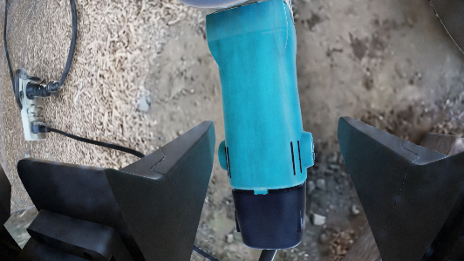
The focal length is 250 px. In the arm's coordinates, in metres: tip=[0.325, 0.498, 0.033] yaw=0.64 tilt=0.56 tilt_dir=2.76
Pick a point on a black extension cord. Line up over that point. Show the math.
Black extension cord: pixel (70, 61)
Going straight down, the gripper lands at: (297, 126)
Offset right in the picture ≈ -0.281 m
Offset up in the picture ≈ 0.081 m
Picture right, in the arm's axes = (cos(yaw), sin(yaw)) = (cos(0.64), sin(0.64)) = (0.802, 0.597)
Picture up, in the arm's axes = (-sin(yaw), cos(yaw)) = (-0.597, 0.802)
Move = offset right × picture right + offset up × picture up = -0.281 × (0.802, 0.597) + 0.081 × (-0.597, 0.802) = (-0.274, -0.103) m
Goal = tip + move = (0.325, 0.498) + (-0.274, -0.103) = (0.051, 0.395) m
Length of the move = √((-0.274)² + (-0.103)²) = 0.293 m
Lined up before the move (within 0.02 m)? 0.293 ≥ 0.02, so no
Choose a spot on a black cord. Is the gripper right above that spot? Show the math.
Black cord: pixel (264, 256)
Going straight down, the gripper lands at: (297, 126)
Offset right in the picture ≈ -0.025 m
Offset up in the picture ≈ -0.101 m
Picture right, in the arm's axes = (cos(yaw), sin(yaw)) = (cos(0.64), sin(0.64)) = (0.802, 0.597)
Picture up, in the arm's axes = (-sin(yaw), cos(yaw)) = (-0.597, 0.802)
Move = offset right × picture right + offset up × picture up = -0.025 × (0.802, 0.597) + (-0.101) × (-0.597, 0.802) = (0.040, -0.096) m
Goal = tip + move = (0.325, 0.498) + (0.040, -0.096) = (0.365, 0.402) m
Length of the move = √(0.040² + (-0.096)²) = 0.104 m
Lined up (within 0.02 m)? 0.104 ≥ 0.02, so no
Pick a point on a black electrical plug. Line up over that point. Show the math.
Black electrical plug: pixel (47, 88)
Going straight down, the gripper lands at: (297, 126)
Offset right in the picture ≈ -0.343 m
Offset up in the picture ≈ 0.050 m
Picture right, in the arm's axes = (cos(yaw), sin(yaw)) = (cos(0.64), sin(0.64)) = (0.802, 0.597)
Picture up, in the arm's axes = (-sin(yaw), cos(yaw)) = (-0.597, 0.802)
Move = offset right × picture right + offset up × picture up = -0.343 × (0.802, 0.597) + 0.050 × (-0.597, 0.802) = (-0.305, -0.165) m
Goal = tip + move = (0.325, 0.498) + (-0.305, -0.165) = (0.020, 0.333) m
Length of the move = √((-0.305)² + (-0.165)²) = 0.347 m
Lined up before the move (within 0.02 m)? 0.347 ≥ 0.02, so no
